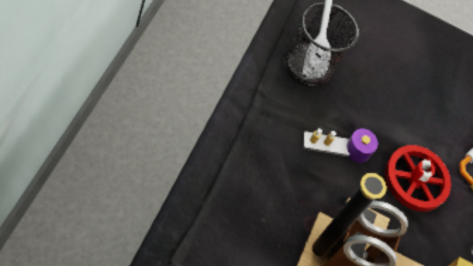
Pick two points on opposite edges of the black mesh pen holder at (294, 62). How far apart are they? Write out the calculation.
Actual size ≈ 7.8 cm
Edge pixels: (295, 33), (343, 56)
Size in pixels = √((343 − 295)² + (56 − 33)²) = 53 px
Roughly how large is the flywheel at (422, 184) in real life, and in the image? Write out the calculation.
Actual size ≈ 9.9 cm
Edge pixels: (392, 154), (441, 203)
Size in pixels = √((441 − 392)² + (203 − 154)²) = 69 px
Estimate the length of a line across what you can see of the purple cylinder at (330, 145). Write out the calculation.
Actual size ≈ 10.7 cm
Edge pixels: (303, 145), (376, 145)
Size in pixels = 376 − 303 = 73 px
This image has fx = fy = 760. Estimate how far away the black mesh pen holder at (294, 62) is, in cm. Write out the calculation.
Distance from the camera = focal length × actual size / size in pixels = 760 × 7.8 / 53 = 111.8 cm
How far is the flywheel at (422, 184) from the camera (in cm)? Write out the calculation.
Distance from the camera = focal length × actual size / size in pixels = 760 × 9.9 / 69 = 109.0 cm
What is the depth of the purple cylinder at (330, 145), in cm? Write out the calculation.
Distance from the camera = focal length × actual size / size in pixels = 760 × 10.7 / 73 = 111.4 cm
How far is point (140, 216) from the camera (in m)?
1.704
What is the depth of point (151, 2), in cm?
197.6
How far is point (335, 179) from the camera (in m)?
1.070
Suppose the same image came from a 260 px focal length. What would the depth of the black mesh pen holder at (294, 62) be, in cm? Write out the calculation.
Distance from the camera = focal length × actual size / size in pixels = 260 × 7.8 / 53 = 38.3 cm
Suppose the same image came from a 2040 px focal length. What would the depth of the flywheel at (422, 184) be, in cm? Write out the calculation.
Distance from the camera = focal length × actual size / size in pixels = 2040 × 9.9 / 69 = 292.7 cm
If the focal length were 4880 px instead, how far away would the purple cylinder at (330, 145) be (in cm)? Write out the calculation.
Distance from the camera = focal length × actual size / size in pixels = 4880 × 10.7 / 73 = 715.3 cm
